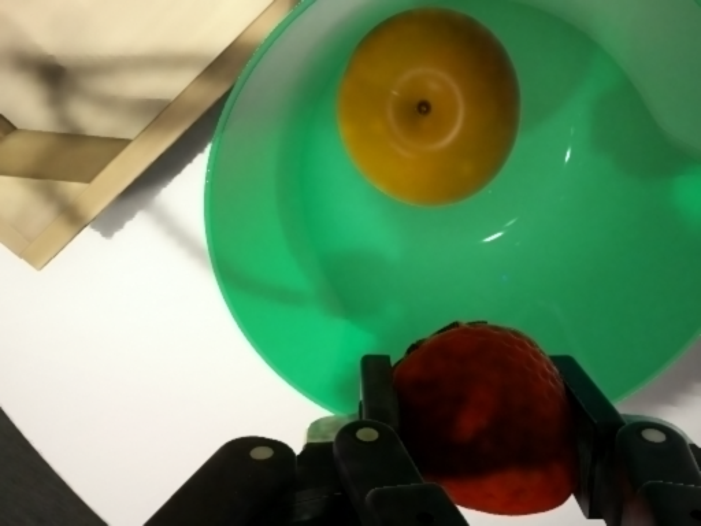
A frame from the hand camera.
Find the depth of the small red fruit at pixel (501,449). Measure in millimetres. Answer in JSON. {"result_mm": 136}
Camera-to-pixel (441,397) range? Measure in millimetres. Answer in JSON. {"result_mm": 140}
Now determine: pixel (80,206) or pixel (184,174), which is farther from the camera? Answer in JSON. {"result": "pixel (184,174)"}
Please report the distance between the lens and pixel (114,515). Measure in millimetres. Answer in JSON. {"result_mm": 356}
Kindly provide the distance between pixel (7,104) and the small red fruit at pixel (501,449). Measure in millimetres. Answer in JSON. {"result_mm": 219}
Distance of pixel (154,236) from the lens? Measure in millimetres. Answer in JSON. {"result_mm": 282}
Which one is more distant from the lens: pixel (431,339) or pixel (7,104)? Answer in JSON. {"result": "pixel (7,104)"}
